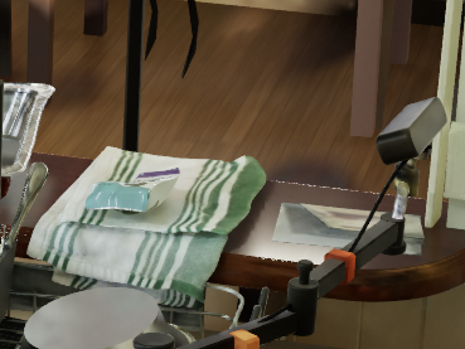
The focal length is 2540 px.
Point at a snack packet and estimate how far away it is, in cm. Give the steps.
Pixel: (146, 183)
Opposite edges: (85, 204), (173, 186)
Span in the image = sqrt((173 - 85)^2 + (204 - 186)^2) = 90 px
True span: about 11.5 cm
Depth = focal length * true span / span in the image = 2540 * 11.5 / 90 = 324.6 cm
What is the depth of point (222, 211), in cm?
321.6
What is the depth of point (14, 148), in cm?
343.9
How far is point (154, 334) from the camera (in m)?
2.290
